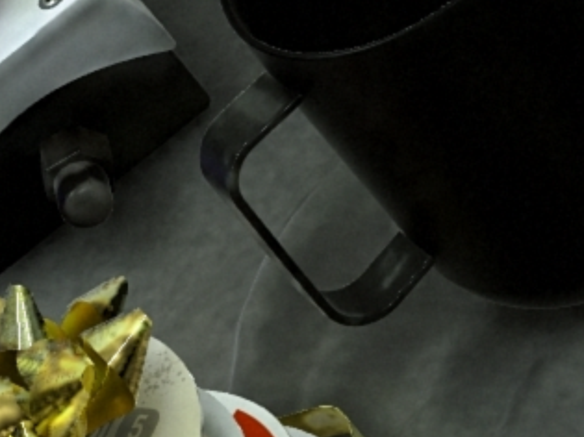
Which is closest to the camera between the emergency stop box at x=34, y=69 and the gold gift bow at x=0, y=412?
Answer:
the gold gift bow
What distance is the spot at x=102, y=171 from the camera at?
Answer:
844 millimeters
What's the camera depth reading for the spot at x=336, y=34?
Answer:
759 millimeters
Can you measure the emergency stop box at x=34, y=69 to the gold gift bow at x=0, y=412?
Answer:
200 millimeters
